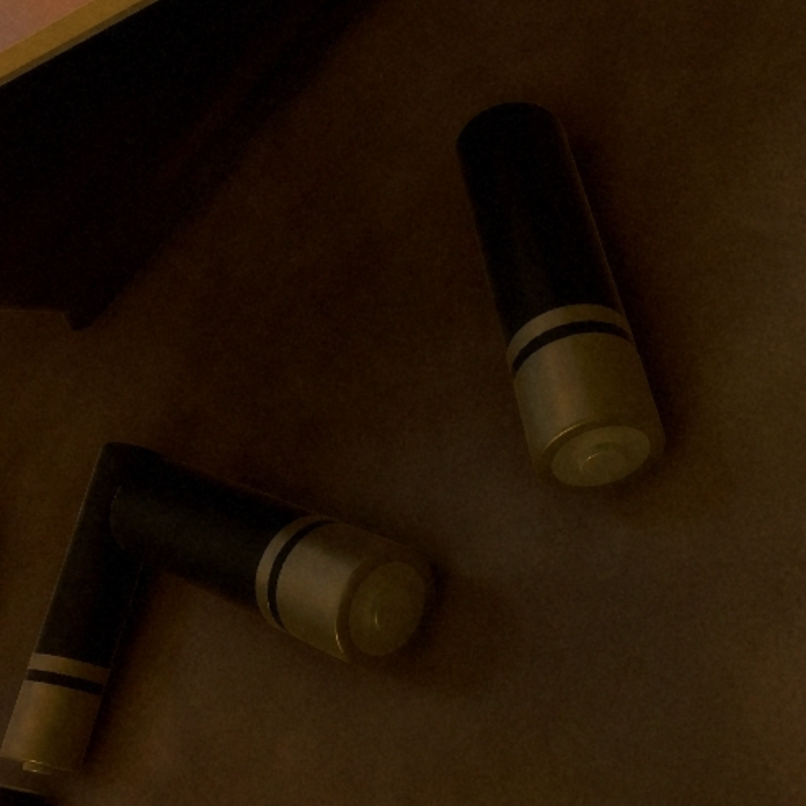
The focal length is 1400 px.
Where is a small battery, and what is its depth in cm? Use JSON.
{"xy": [49, 721], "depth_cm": 18.1}
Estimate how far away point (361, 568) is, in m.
0.152
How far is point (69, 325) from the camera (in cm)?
23.3
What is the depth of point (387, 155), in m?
0.203
